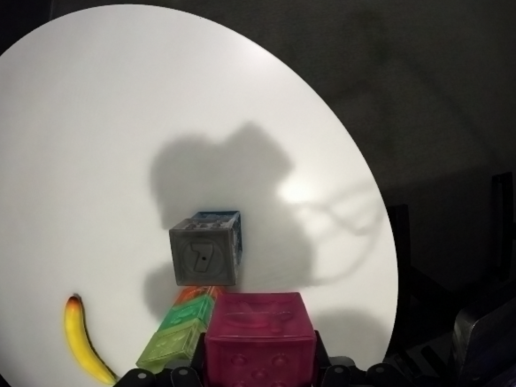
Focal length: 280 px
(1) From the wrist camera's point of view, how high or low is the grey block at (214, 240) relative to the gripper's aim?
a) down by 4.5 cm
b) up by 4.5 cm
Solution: b
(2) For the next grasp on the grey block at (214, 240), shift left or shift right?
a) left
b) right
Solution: a
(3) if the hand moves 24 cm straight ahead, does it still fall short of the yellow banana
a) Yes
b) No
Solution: b
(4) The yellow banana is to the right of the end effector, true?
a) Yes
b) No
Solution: b
